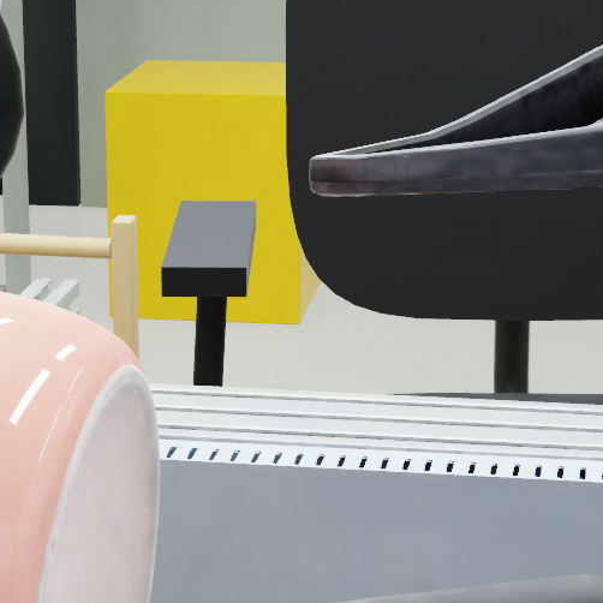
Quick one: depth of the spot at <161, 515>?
105 cm

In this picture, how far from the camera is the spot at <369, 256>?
217 cm

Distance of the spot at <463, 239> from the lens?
216 cm

